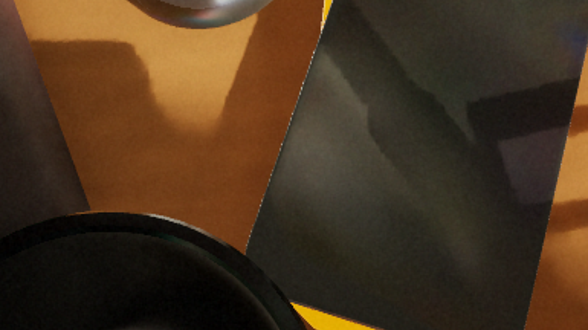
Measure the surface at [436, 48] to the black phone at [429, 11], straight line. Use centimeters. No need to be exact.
About 1 cm.

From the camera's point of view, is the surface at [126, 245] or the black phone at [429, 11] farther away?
I think the black phone at [429, 11].

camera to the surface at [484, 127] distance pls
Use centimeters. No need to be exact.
Somewhere near 19 cm.

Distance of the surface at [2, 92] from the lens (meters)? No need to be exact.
Depth: 0.19 m.

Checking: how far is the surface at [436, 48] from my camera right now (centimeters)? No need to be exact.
20 cm from the camera.

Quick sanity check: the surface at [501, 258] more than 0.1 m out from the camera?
Yes.

